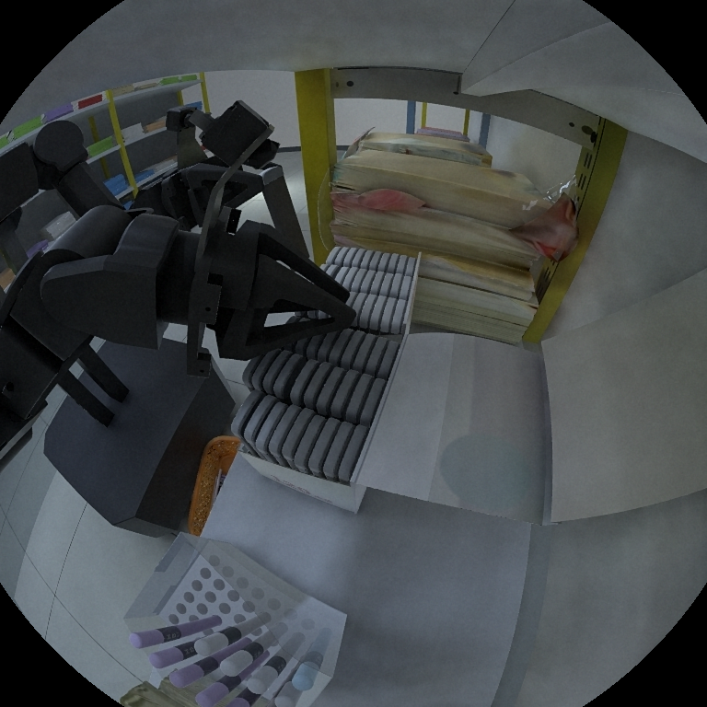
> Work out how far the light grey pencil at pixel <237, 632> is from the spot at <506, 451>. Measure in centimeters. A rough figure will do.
17 centimeters.
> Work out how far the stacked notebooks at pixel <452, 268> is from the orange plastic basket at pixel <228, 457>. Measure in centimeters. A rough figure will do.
86 centimeters.
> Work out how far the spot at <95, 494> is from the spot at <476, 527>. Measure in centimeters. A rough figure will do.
90 centimeters.
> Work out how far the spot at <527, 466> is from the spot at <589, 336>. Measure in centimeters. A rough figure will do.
8 centimeters.
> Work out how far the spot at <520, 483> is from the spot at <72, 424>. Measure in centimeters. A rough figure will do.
116 centimeters.
